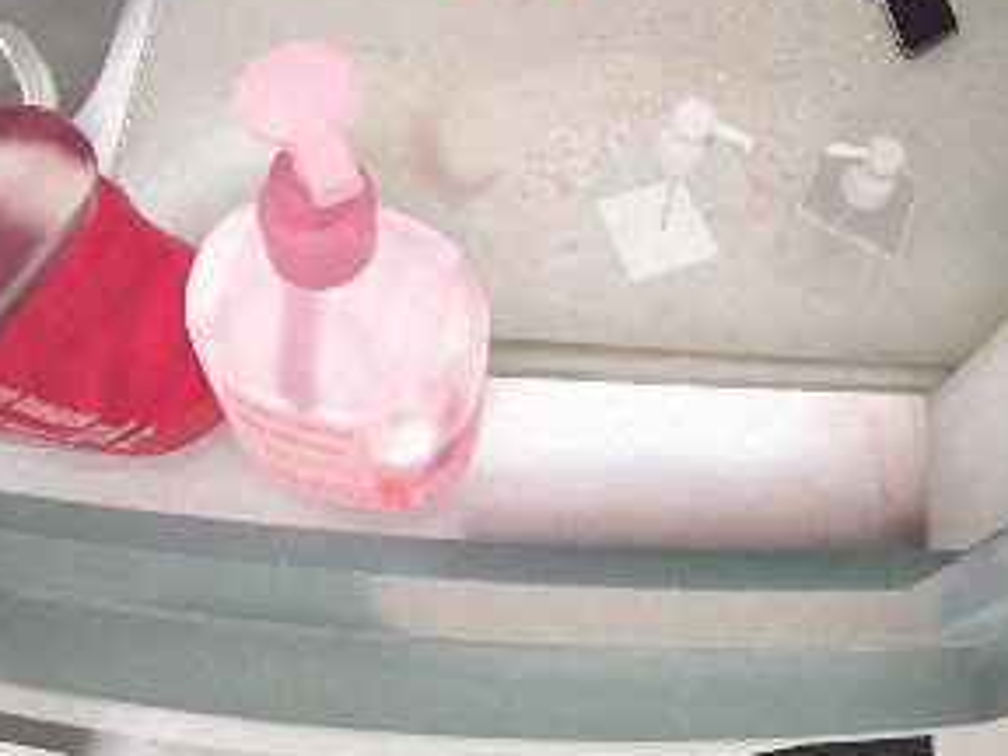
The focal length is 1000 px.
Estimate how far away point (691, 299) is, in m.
0.59
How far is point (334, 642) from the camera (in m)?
0.36
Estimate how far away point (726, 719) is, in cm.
37.0
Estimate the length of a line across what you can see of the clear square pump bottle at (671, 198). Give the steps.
Physical size ~ 9.1 cm
Opposite edges: (647, 119), (692, 265)
Size in pixels = sqrt((692 - 647)**2 + (265 - 119)**2) = 153 px
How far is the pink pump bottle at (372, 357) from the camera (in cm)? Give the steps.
Physical size ~ 10.1 cm
Opposite edges: (200, 353), (486, 361)
Size in pixels = sqrt((486 - 200)**2 + (361 - 353)**2) = 286 px
Depth = focal length * physical size / size in pixels = 1000 * 10.1 / 286 = 35.3 cm
